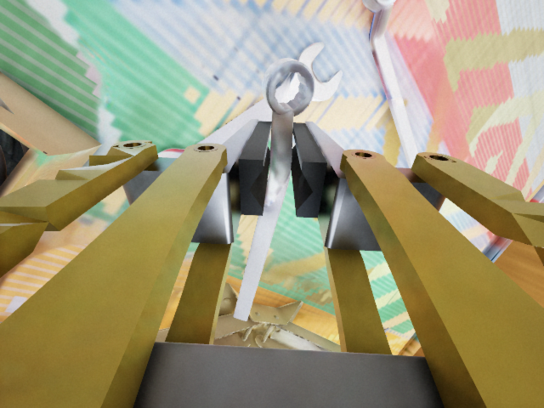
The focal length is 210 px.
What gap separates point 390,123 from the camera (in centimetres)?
26.6

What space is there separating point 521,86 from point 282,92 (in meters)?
0.428

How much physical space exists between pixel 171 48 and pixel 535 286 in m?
1.695

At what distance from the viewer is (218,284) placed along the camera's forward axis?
0.050 metres

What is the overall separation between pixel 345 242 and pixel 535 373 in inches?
1.85

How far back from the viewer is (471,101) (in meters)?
0.311

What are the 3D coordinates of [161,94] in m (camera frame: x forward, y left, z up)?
(0.170, 0.089, 0.088)

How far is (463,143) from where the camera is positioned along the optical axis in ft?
1.104

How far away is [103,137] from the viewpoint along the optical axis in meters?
0.166

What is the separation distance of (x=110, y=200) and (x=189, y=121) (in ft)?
0.324

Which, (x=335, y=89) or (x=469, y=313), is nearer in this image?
(x=469, y=313)

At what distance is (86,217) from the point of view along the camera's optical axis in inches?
7.22

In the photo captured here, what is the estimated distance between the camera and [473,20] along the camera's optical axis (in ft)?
0.853

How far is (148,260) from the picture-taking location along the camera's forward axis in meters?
0.020

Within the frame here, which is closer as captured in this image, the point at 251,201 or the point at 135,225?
the point at 135,225

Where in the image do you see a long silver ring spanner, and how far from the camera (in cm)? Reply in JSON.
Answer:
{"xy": [401, 119], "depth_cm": 25.0}

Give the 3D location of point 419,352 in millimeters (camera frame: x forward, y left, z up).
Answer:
(1066, -745, -749)

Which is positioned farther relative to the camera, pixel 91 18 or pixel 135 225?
pixel 91 18
